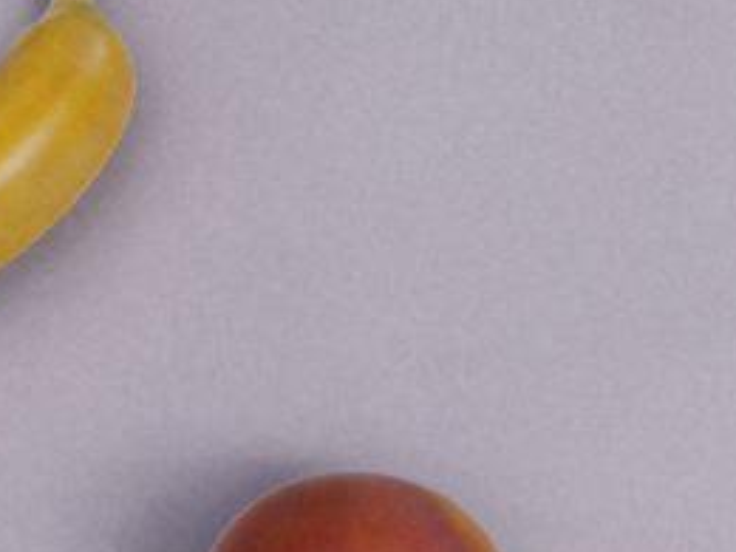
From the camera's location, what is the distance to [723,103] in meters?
0.24

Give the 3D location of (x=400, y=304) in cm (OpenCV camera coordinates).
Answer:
(0.9, 0.9, 21.6)

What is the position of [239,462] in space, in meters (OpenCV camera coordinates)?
(-0.034, 0.049, 0.199)

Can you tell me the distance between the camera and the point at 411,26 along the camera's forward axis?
252 mm

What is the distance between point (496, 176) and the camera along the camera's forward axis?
0.23 metres

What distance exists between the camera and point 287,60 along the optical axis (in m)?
0.25

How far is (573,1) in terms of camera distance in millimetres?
255

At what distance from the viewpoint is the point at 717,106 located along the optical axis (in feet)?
0.79

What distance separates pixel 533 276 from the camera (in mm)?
219

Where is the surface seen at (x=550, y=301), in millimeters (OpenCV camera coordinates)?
(50, 8, 216)

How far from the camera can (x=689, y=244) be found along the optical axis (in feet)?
0.73

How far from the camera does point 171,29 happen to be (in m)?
0.25

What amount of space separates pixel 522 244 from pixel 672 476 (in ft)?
0.24
